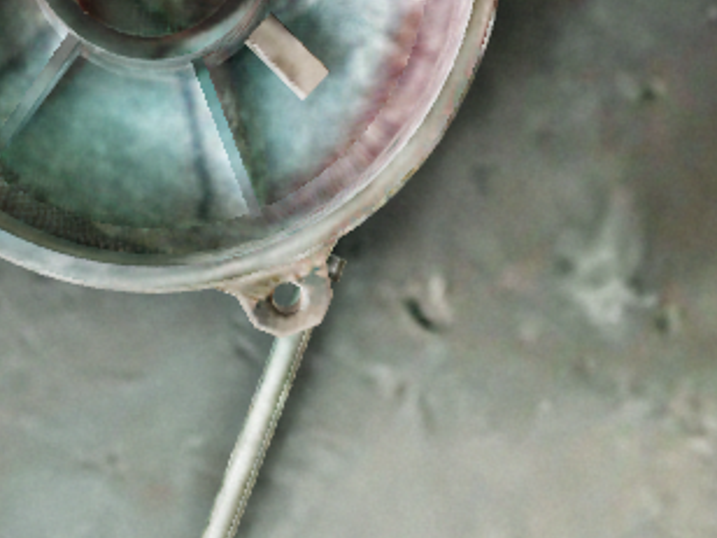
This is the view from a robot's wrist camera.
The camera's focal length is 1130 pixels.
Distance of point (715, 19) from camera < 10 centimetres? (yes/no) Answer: No.
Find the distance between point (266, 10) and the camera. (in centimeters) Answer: 19.6 centimetres.
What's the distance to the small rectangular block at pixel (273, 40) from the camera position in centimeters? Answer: 19.1 centimetres.
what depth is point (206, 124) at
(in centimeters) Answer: 19.7 centimetres.
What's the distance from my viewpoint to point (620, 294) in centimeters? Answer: 21.7 centimetres.
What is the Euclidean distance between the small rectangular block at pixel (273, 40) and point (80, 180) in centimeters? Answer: 4.1 centimetres.
